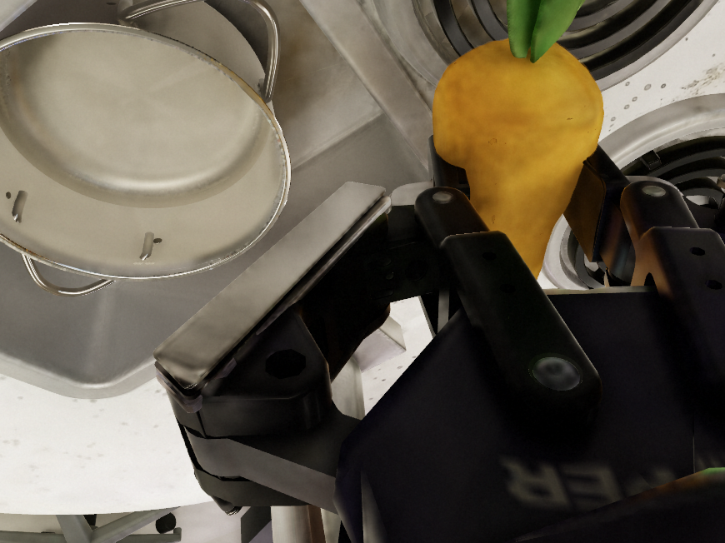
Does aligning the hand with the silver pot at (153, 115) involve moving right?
no
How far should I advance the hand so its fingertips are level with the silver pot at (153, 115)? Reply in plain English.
11.1 centimetres in the pointing direction.
